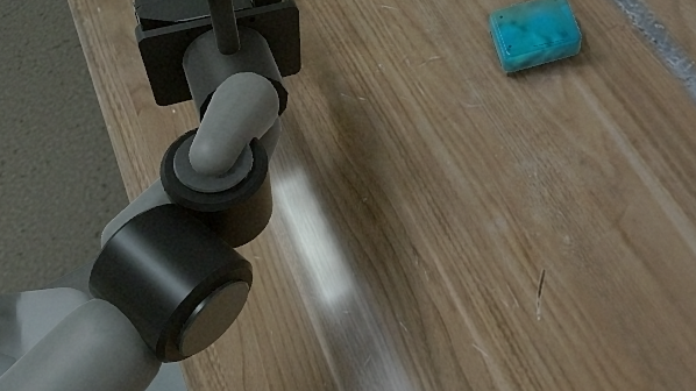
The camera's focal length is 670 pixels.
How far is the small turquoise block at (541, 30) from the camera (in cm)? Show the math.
Real span: about 6.9 cm
Opposite edges: (493, 43), (575, 21)
Apparent span = sqrt((575 - 493)^2 + (43 - 21)^2) = 85 px
Distance from the camera = focal length * real span / apparent span = 670 * 6.9 / 85 = 54.4 cm
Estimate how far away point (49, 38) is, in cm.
183.8
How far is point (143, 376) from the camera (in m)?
0.32
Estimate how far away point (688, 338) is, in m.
0.47
